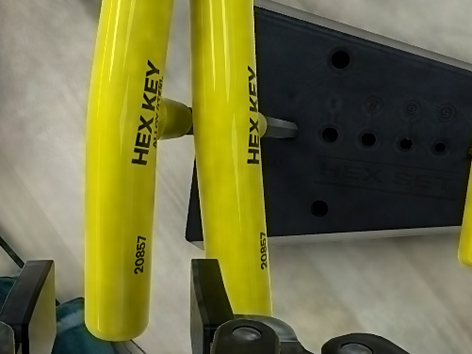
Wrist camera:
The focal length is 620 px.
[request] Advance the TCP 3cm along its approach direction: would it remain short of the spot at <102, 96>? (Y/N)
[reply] N
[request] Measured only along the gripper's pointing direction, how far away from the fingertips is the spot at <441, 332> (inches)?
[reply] 6.0in more.
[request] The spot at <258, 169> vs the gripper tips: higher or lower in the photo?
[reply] In the photo, the spot at <258, 169> appears higher than the gripper tips.
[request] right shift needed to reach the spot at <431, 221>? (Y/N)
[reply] Y
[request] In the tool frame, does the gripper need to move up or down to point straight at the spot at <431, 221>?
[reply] Shift down.
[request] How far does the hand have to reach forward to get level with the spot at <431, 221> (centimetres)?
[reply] 14.3cm.
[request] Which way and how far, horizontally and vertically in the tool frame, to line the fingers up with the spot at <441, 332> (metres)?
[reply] Move the gripper 0.165m right and 0.095m down.
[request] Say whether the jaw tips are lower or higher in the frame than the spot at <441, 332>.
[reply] The jaw tips are higher in the frame.
